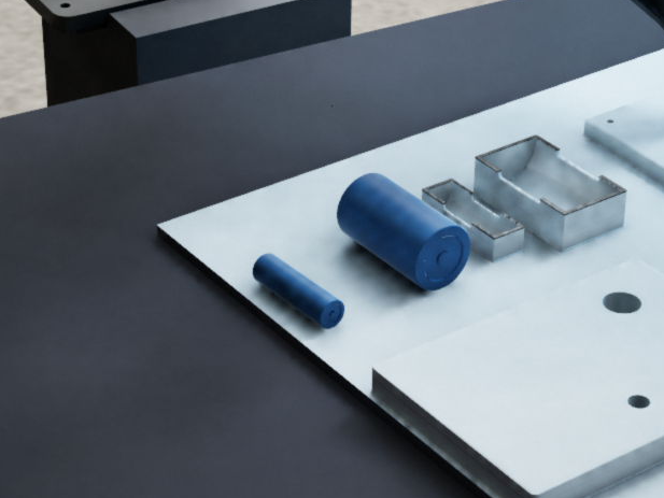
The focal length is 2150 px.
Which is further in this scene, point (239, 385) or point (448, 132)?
point (448, 132)

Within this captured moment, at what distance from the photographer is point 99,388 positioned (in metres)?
0.92

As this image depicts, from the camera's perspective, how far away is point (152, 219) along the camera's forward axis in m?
1.03

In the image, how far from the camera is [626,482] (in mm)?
856

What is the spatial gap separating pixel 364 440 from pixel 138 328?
0.419 ft

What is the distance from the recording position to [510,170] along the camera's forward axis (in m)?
1.05

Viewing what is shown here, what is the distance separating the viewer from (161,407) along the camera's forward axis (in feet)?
2.97

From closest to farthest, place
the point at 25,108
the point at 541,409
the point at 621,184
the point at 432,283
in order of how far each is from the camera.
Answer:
the point at 541,409, the point at 432,283, the point at 621,184, the point at 25,108

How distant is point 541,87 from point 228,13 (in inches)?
7.66

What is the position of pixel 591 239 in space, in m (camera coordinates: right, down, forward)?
(0.121, -0.005, 1.010)

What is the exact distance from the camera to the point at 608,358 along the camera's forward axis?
0.90 meters

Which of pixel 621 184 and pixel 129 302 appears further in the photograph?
pixel 621 184

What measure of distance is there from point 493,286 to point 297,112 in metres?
0.20

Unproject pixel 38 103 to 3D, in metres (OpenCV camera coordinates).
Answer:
(-0.400, -0.198, 2.926)

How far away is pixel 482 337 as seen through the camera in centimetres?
91.7

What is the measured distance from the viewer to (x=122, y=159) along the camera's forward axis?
1083 millimetres

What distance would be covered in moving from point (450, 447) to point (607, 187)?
205 mm

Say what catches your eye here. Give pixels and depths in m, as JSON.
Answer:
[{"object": "thin blue cylinder", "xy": [296, 294], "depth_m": 0.949}, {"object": "large blue cylinder", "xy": [376, 226], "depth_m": 0.974}]
